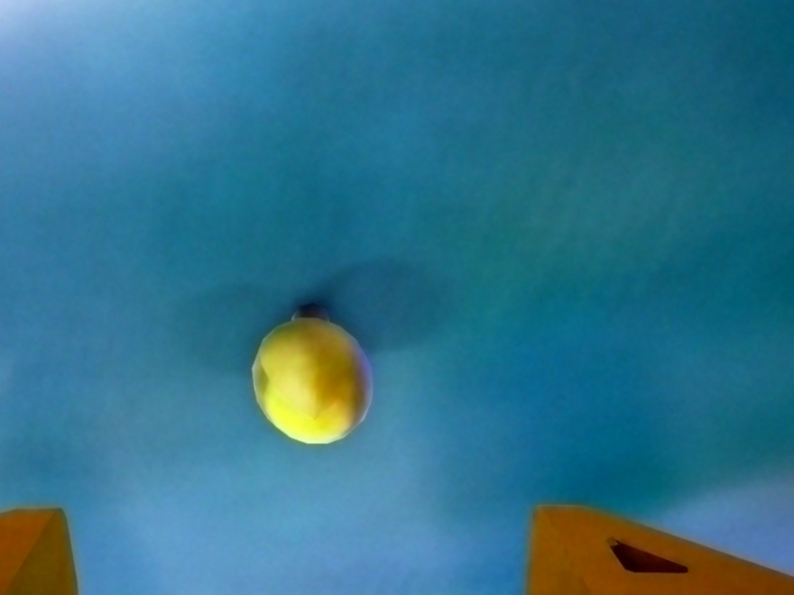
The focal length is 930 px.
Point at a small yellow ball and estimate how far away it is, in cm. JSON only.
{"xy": [322, 370], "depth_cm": 15.0}
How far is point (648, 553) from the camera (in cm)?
7.4
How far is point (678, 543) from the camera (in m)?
0.075
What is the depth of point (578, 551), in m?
0.074
